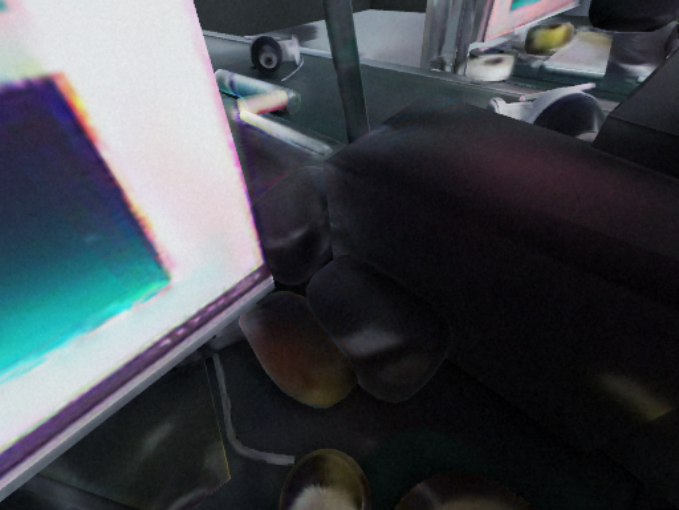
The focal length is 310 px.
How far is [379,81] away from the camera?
81.4 centimetres

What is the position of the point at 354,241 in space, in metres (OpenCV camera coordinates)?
(0.011, -0.010, 0.228)

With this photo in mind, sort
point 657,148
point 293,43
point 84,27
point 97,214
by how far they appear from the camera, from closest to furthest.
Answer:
point 84,27
point 97,214
point 657,148
point 293,43

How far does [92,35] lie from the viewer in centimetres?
9.5

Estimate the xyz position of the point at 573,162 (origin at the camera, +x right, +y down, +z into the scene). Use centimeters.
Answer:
(12.1, -4.8, 15.7)

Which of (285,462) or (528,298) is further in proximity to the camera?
(285,462)

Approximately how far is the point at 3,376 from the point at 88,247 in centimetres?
6.1

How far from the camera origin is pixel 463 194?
150mm

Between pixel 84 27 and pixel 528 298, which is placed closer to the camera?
pixel 84 27

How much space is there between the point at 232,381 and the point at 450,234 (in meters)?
0.198

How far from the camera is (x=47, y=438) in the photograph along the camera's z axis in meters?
0.148

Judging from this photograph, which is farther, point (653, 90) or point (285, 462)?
point (285, 462)

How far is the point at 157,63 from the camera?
0.111m

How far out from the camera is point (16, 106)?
0.091 metres

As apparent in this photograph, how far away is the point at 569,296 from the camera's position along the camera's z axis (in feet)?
0.440

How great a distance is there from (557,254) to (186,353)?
20.9 centimetres

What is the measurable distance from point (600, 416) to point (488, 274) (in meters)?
0.094

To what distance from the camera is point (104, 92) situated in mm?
104

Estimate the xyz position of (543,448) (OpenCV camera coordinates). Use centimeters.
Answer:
(13.2, 12.5, 19.8)

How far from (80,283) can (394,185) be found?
0.154 metres

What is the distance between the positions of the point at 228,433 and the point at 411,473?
0.405 ft

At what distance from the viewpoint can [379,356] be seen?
0.617 feet

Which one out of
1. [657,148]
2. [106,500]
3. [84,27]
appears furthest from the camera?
[106,500]
